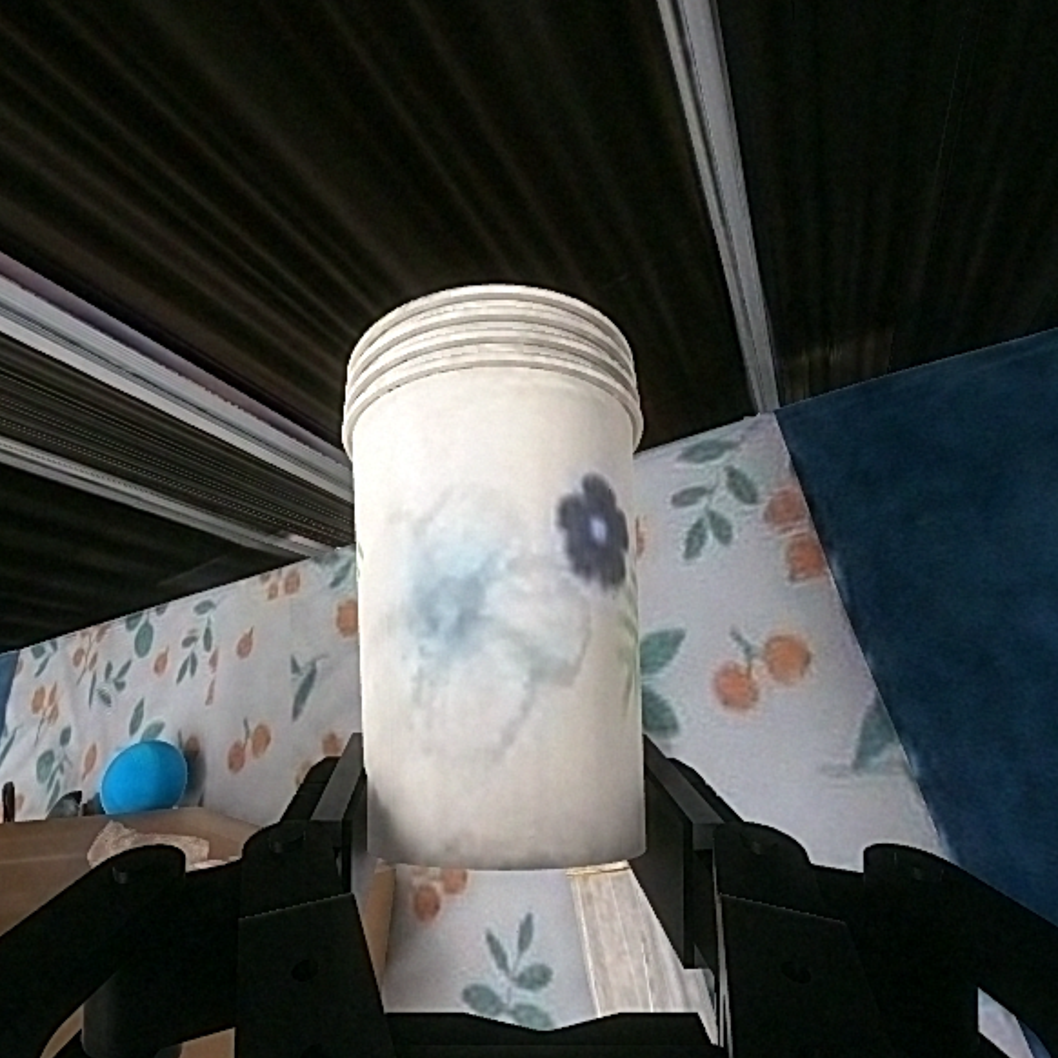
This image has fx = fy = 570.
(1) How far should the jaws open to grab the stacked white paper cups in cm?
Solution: 5.4
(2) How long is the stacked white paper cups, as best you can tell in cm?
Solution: 10.4
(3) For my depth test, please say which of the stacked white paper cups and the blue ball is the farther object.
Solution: blue ball
